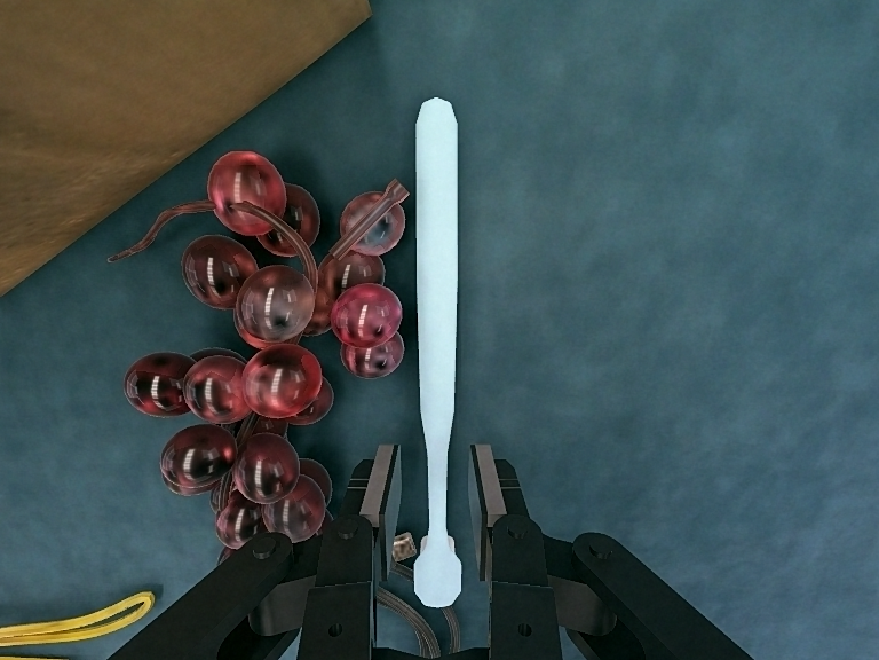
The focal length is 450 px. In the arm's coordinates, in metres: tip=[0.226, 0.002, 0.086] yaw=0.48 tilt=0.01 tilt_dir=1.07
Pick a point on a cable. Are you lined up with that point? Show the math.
Cable: pixel (408, 614)
Where the gripper would land: (434, 451)
Offset right in the picture ≈ -0.012 m
Offset up in the picture ≈ -0.084 m
Picture right, in the arm's axes = (cos(yaw), sin(yaw)) = (cos(0.48), sin(0.48)) = (0.887, 0.462)
Picture up, in the arm's axes = (-sin(yaw), cos(yaw)) = (-0.462, 0.887)
Move = offset right × picture right + offset up × picture up = -0.012 × (0.887, 0.462) + (-0.084) × (-0.462, 0.887) = (0.028, -0.080) m
Target = tip + move = (0.226, 0.002) + (0.028, -0.080) = (0.254, -0.078) m
Length of the move = √(0.028² + (-0.080)²) = 0.085 m
Lined up (within 0.02 m)? 0.085 ≥ 0.02, so no
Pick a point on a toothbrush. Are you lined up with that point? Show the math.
Toothbrush: pixel (443, 198)
Where the gripper would land: (434, 451)
Offset right in the picture ≈ 0.002 m
Offset up in the picture ≈ 0.089 m
Picture right, in the arm's axes = (cos(yaw), sin(yaw)) = (cos(0.48), sin(0.48)) = (0.887, 0.462)
Picture up, in the arm's axes = (-sin(yaw), cos(yaw)) = (-0.462, 0.887)
Move = offset right × picture right + offset up × picture up = 0.002 × (0.887, 0.462) + 0.089 × (-0.462, 0.887) = (-0.039, 0.080) m
Target = tip + move = (0.226, 0.002) + (-0.039, 0.080) = (0.187, 0.082) m
Length of the move = √((-0.039)² + 0.080²) = 0.089 m
Lined up (within 0.02 m)? 0.089 ≥ 0.02, so no
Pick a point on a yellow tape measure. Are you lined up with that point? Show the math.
Yellow tape measure: pixel (28, 631)
Where the gripper would land: (434, 451)
Offset right in the picture ≈ -0.168 m
Offset up in the picture ≈ -0.083 m
Picture right, in the arm's axes = (cos(yaw), sin(yaw)) = (cos(0.48), sin(0.48)) = (0.887, 0.462)
Picture up, in the arm's axes = (-sin(yaw), cos(yaw)) = (-0.462, 0.887)
Move = offset right × picture right + offset up × picture up = -0.168 × (0.887, 0.462) + (-0.083) × (-0.462, 0.887) = (-0.111, -0.151) m
Target = tip + move = (0.226, 0.002) + (-0.111, -0.151) = (0.115, -0.149) m
Length of the move = √((-0.111)² + (-0.151)²) = 0.187 m
Lined up (within 0.02 m)? 0.187 ≥ 0.02, so no
